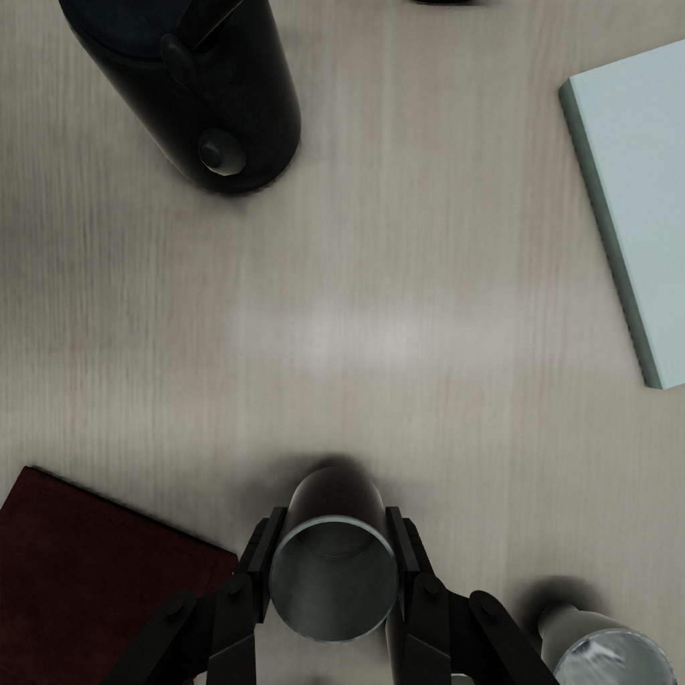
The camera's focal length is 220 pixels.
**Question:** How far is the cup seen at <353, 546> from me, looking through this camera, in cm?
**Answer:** 13.2 centimetres.

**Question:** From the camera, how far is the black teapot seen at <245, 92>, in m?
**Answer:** 0.099 metres.

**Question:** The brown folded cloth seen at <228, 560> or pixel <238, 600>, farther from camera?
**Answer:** The brown folded cloth seen at <228, 560>.

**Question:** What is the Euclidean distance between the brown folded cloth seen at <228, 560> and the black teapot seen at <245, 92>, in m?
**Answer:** 0.272 metres.

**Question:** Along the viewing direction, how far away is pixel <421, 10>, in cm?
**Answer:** 14.4 centimetres.

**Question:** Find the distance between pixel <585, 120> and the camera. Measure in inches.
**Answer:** 5.5 inches.

